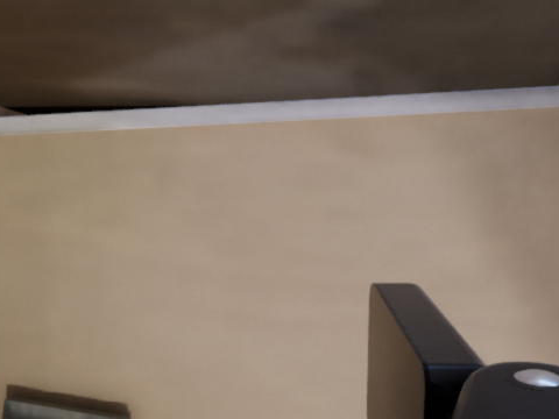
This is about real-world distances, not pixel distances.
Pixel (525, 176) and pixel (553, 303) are 4.3cm apart.
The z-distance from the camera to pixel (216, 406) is 28.6cm.
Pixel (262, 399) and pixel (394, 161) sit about 9.6cm from each other.
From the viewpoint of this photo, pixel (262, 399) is 28.3cm away.
